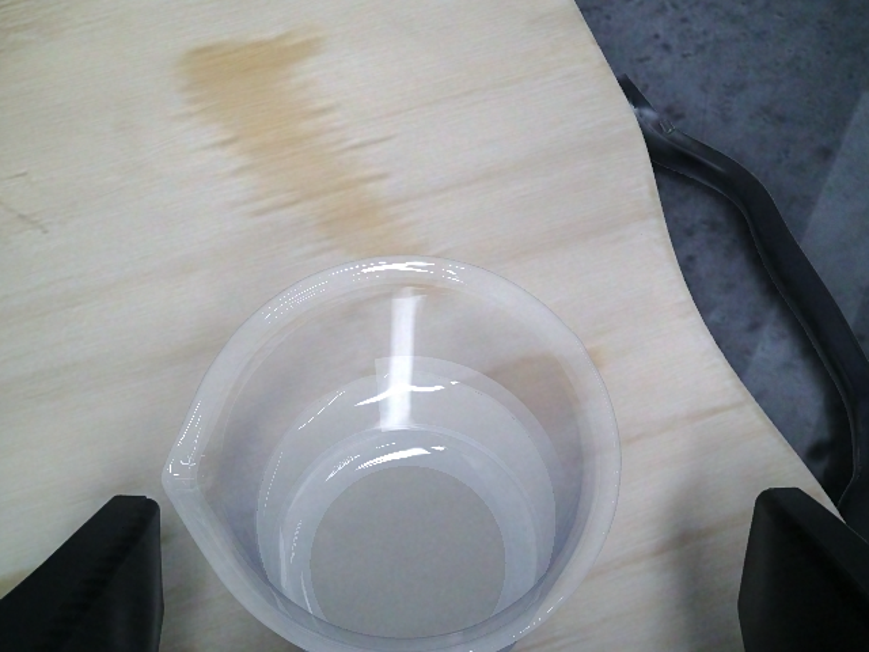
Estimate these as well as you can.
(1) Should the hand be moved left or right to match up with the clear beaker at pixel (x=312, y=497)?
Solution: Left.
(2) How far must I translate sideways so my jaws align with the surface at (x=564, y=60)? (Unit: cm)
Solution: Right 2.5 centimeters.
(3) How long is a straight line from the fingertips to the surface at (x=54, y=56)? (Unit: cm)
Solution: 14.0 centimeters.
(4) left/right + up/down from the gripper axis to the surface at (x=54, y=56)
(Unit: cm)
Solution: Left 8.1 centimeters; up 4.5 centimeters.
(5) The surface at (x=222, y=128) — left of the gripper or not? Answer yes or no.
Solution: Yes.
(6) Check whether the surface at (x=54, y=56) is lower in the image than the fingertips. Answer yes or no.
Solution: No.
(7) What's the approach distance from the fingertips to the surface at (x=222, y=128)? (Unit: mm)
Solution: 92 millimeters.
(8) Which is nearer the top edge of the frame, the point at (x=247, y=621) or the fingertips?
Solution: The fingertips.
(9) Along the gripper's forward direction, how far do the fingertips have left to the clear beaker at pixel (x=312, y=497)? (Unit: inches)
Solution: 0.3 inches.
